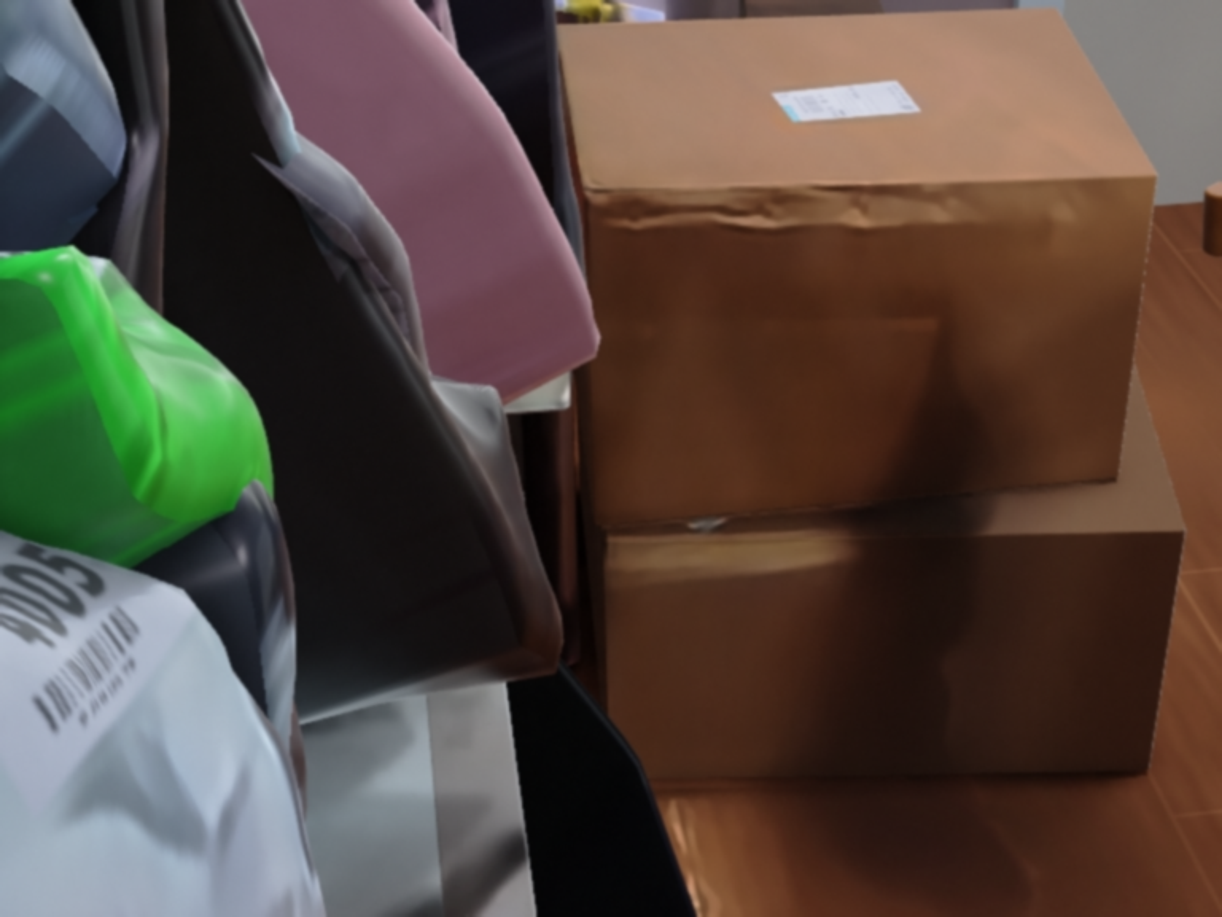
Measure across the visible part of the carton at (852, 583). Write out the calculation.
True size ≈ 56.7 cm
Endpoints: (590, 600), (1180, 563)
Size in pixels = √((1180 − 590)² + (600 − 563)²) = 591 px
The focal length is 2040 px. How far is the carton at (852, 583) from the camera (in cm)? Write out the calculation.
Depth = focal length × true size ÷ size in pixels = 2040 × 56.7 ÷ 591 = 195.7 cm
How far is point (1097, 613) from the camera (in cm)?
198.1
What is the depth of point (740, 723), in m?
2.06
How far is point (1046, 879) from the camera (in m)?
1.96
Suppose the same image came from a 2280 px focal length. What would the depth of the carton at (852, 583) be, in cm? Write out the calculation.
Depth = focal length × true size ÷ size in pixels = 2280 × 56.7 ÷ 591 = 218.7 cm
